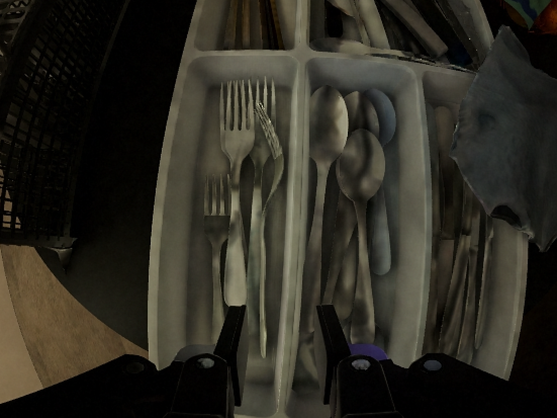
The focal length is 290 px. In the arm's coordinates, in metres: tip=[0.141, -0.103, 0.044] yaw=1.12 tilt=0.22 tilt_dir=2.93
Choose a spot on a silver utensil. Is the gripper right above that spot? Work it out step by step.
Silver utensil: pixel (237, 269)
Going straight down, the gripper lands at: (286, 291)
Offset right in the image ≈ -0.038 m
Offset up in the image ≈ 0.009 m
Image right, in the arm's axes = (cos(yaw), sin(yaw)) = (cos(1.12), sin(1.12)) = (0.436, 0.900)
Image up, in the arm's axes = (-sin(yaw), cos(yaw)) = (-0.900, 0.436)
Move = offset right × image right + offset up × image up = -0.038 × (0.436, 0.900) + 0.009 × (-0.900, 0.436) = (-0.025, -0.030) m
New position = tip + move = (0.141, -0.103) + (-0.025, -0.030) = (0.116, -0.133) m
Distance to move = √((-0.025)² + (-0.030)²) = 0.039 m
Lined up (within 0.02 m)? 0.039 ≥ 0.02, so no
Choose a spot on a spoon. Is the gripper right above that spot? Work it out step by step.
Spoon: pixel (368, 167)
Going straight down, the gripper lands at: (286, 291)
Offset right in the image ≈ 0.060 m
Offset up in the image ≈ 0.085 m
Image right, in the arm's axes = (cos(yaw), sin(yaw)) = (cos(1.12), sin(1.12)) = (0.436, 0.900)
Image up, in the arm's axes = (-sin(yaw), cos(yaw)) = (-0.900, 0.436)
Move = offset right × image right + offset up × image up = 0.060 × (0.436, 0.900) + 0.085 × (-0.900, 0.436) = (-0.050, 0.091) m
New position = tip + move = (0.141, -0.103) + (-0.050, 0.091) = (0.091, -0.012) m
Distance to move = √((-0.050)² + 0.091²) = 0.104 m
Lined up (within 0.02 m)? 0.104 ≥ 0.02, so no
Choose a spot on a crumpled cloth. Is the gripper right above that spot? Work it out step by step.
Crumpled cloth: pixel (518, 159)
Going straight down, the gripper lands at: (286, 291)
Offset right in the image ≈ 0.174 m
Offset up in the image ≈ 0.082 m
Image right, in the arm's axes = (cos(yaw), sin(yaw)) = (cos(1.12), sin(1.12)) = (0.436, 0.900)
Image up, in the arm's axes = (-sin(yaw), cos(yaw)) = (-0.900, 0.436)
Move = offset right × image right + offset up × image up = 0.174 × (0.436, 0.900) + 0.082 × (-0.900, 0.436) = (0.002, 0.192) m
New position = tip + move = (0.141, -0.103) + (0.002, 0.192) = (0.143, 0.089) m
Distance to move = √(0.002² + 0.192²) = 0.192 m
Lined up (within 0.02 m)? 0.192 ≥ 0.02, so no
